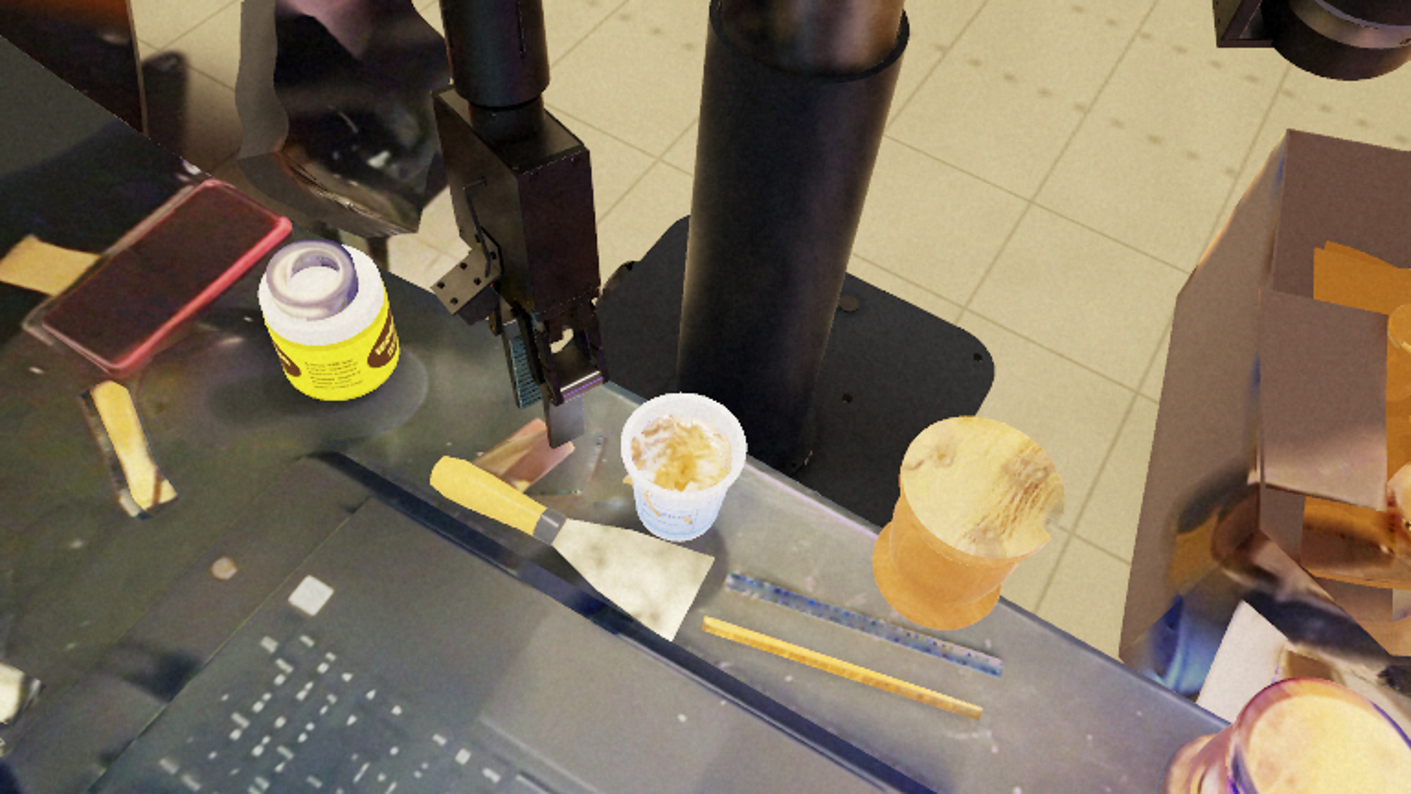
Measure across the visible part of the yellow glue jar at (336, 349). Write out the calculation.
True size ≈ 7.5 cm
Endpoints: (283, 366), (395, 332)
Size in pixels = √((395 - 283)² + (366 - 332)²) = 117 px
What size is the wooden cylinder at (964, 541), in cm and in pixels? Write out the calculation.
True size ≈ 13.6 cm
Endpoints: (935, 628), (1004, 423)
Size in pixels = √((1004 - 935)² + (628 - 423)²) = 216 px
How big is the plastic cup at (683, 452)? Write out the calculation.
True size ≈ 9.4 cm
Endpoints: (683, 393), (683, 539)
Size in pixels = 539 - 393 = 146 px
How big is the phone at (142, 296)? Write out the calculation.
True size ≈ 16.9 cm
Endpoints: (77, 352), (258, 201)
Size in pixels = √((258 - 77)² + (352 - 201)²) = 236 px
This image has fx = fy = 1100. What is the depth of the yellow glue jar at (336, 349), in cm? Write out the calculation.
Distance = focal length · true size / size in pixels = 1100 · 7.5 / 117 = 70.5 cm
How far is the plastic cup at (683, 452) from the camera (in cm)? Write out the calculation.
Distance = focal length · true size / size in pixels = 1100 · 9.4 / 146 = 70.8 cm
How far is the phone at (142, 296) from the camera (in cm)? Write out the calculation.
Distance = focal length · true size / size in pixels = 1100 · 16.9 / 236 = 78.8 cm
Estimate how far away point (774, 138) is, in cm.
85.9
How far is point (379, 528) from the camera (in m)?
0.668
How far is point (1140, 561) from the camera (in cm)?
152.9
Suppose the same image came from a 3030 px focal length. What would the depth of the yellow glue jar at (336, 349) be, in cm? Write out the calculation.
Distance = focal length · true size / size in pixels = 3030 · 7.5 / 117 = 194.2 cm
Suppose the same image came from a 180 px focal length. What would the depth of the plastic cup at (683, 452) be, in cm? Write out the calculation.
Distance = focal length · true size / size in pixels = 180 · 9.4 / 146 = 11.6 cm
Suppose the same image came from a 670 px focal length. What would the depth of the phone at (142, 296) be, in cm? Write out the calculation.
Distance = focal length · true size / size in pixels = 670 · 16.9 / 236 = 48.0 cm
